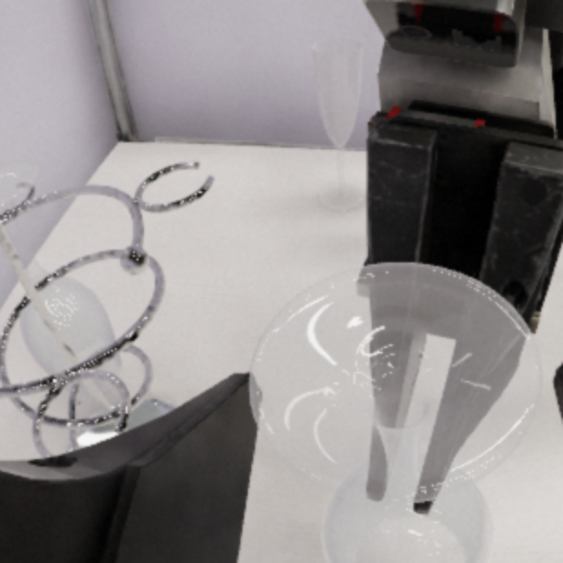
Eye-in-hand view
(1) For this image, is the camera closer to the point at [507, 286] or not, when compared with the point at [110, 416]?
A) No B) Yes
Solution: B)
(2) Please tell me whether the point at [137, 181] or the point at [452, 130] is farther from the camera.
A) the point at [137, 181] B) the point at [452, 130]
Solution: A)
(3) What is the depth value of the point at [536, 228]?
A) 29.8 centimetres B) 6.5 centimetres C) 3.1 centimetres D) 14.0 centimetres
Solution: D)
